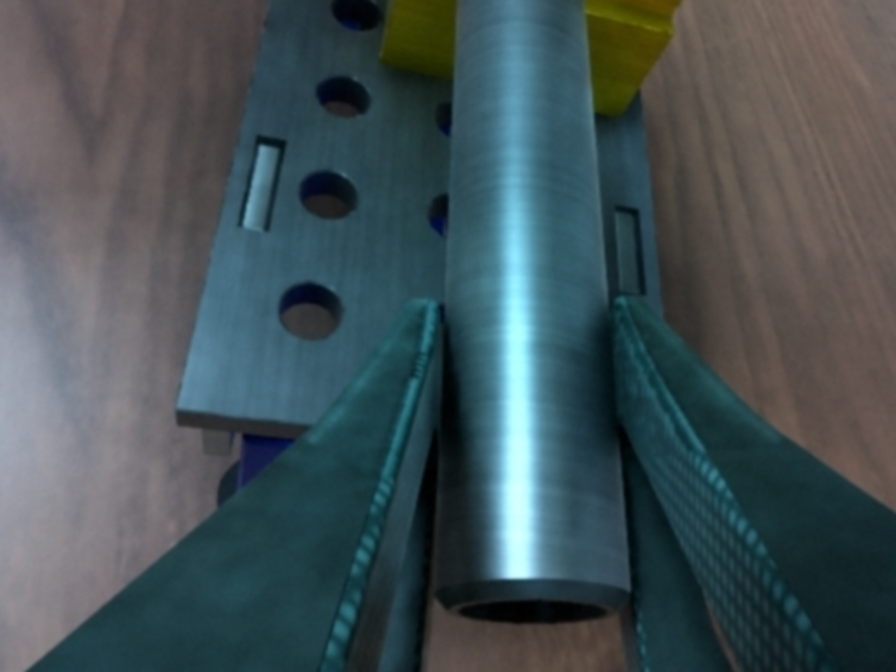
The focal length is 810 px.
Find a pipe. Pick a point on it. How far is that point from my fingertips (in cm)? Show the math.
Where the fingertips would meet: pixel (523, 345), depth ≈ 10.1 cm
Pipe: pixel (534, 401), depth ≈ 8.3 cm
Forward = object depth − fingertip depth = 8.3 − 10.1 = -1.8 cm
Right of the fingertips ≈ 0.0 cm
Down from the fingertips ≈ 0.4 cm
Total distance = √(forward² + right² + down²) = √((-1.8)² + 0.0² + 0.4²) = 1.8 cm
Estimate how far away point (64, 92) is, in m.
0.246
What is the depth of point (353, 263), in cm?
14.3
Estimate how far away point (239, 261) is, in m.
0.137
